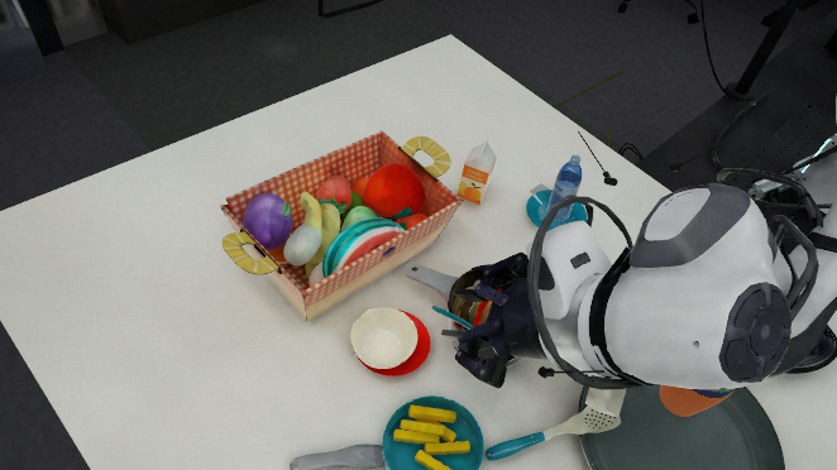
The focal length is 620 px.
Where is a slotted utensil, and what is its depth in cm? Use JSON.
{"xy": [507, 450], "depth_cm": 71.1}
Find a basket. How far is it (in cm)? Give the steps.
Location: (371, 161)
Opposite edges: (317, 158), (371, 281)
Span in pixels = √((371 − 317)² + (281 − 158)²) = 134 px
True span ≈ 18.8 cm
Distance = focal length × true span / span in pixels = 620 × 18.8 / 134 = 87.0 cm
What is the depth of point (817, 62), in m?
1.493
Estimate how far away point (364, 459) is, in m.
0.675
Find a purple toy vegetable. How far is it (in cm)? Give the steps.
Location: (273, 221)
Opposite edges: (251, 199), (288, 238)
Span in pixels = √((288 − 251)² + (238 − 199)²) = 54 px
True span ≈ 6.7 cm
Distance = focal length × true span / span in pixels = 620 × 6.7 / 54 = 76.9 cm
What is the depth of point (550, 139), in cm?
111.0
